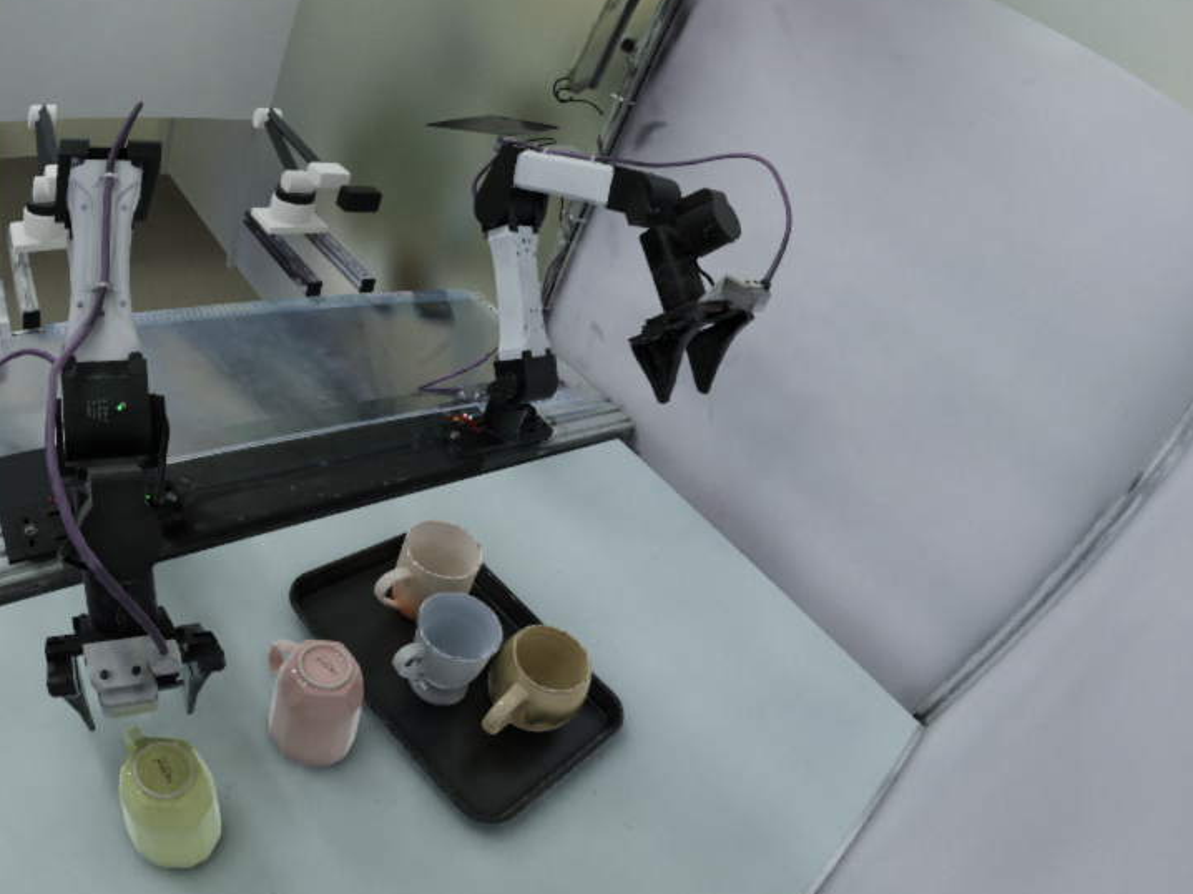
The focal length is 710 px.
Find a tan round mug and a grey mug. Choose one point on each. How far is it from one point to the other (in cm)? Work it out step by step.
Tan round mug: at (540, 675), depth ≈ 76.8 cm
Grey mug: at (461, 622), depth ≈ 72.0 cm
Difference in the image plane ≈ 10.7 cm
Depth difference = 76.8 - 72.0 = 4.8 cm
Total distance = sqrt(difference in the image plane^2 + depth difference^2) = sqrt(10.7^2 + 4.8^2) = 11.7 cm
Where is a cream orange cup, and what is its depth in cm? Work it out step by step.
Position in the image: (457, 550)
Opposite edges: (405, 616), (459, 527)
Apparent size = sqrt((459 - 405)^2 + (616 - 527)^2) = 104 px
Actual size ≈ 11.7 cm
Distance = focal length * actual size / apparent size = 710 * 11.7 / 104 = 79.9 cm
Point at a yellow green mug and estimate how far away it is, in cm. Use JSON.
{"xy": [176, 808], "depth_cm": 41.7}
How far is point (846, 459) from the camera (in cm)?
104.5
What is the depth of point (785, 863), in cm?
68.9
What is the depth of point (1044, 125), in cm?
72.9
